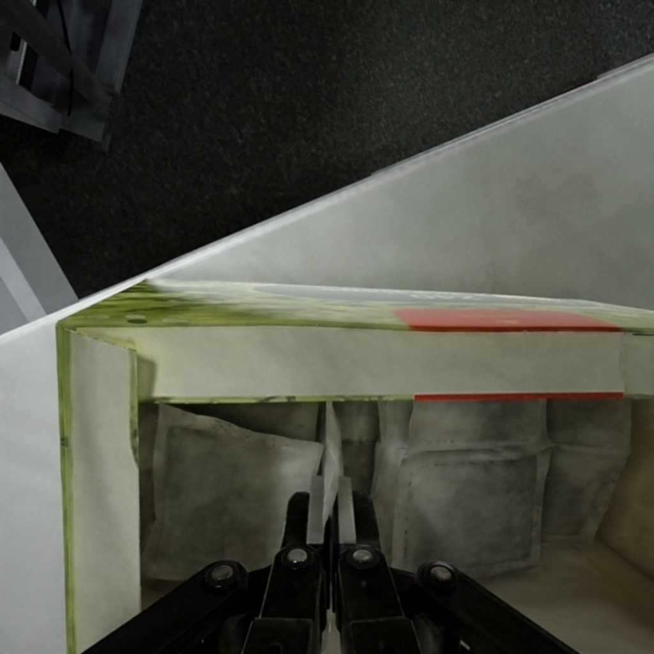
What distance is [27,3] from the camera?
542 mm

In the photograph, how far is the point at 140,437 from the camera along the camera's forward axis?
17.8 centimetres

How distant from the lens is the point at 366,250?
24.2 cm

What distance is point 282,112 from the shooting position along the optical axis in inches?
41.62

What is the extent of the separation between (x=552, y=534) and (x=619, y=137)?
224 millimetres

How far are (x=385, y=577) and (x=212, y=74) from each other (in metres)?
1.130

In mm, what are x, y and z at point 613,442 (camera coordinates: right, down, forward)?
(137, 55, 216)

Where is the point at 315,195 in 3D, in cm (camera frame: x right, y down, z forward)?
(-2.7, -32.3, 111.1)

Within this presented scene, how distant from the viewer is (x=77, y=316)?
0.376ft

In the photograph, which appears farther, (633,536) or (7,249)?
(7,249)

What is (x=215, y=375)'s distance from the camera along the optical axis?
0.377 feet

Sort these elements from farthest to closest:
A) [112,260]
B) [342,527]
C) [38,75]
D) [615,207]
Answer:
[112,260]
[38,75]
[615,207]
[342,527]

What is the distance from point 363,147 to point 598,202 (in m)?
0.925

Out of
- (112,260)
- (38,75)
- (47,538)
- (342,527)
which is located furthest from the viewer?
(112,260)

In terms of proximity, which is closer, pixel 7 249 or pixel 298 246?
pixel 298 246

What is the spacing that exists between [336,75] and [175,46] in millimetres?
361

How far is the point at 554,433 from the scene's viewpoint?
218 mm

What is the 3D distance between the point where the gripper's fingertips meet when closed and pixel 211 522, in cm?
5.1

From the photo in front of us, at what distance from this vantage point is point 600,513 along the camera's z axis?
0.234 meters

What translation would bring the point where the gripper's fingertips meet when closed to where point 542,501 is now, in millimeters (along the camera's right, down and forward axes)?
(102, 22, 58)

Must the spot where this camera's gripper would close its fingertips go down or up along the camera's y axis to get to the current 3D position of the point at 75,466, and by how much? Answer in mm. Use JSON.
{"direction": "up", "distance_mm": 26}

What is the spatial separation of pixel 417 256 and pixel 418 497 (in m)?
0.124

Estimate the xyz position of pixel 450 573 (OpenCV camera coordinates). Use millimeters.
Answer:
(30, 59, 109)

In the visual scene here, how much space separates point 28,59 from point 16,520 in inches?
35.61

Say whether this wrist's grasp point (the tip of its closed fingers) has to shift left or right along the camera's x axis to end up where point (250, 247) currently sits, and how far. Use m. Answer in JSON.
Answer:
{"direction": "left", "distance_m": 0.040}

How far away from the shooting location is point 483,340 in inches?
5.15

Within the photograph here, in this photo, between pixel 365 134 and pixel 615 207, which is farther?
pixel 365 134
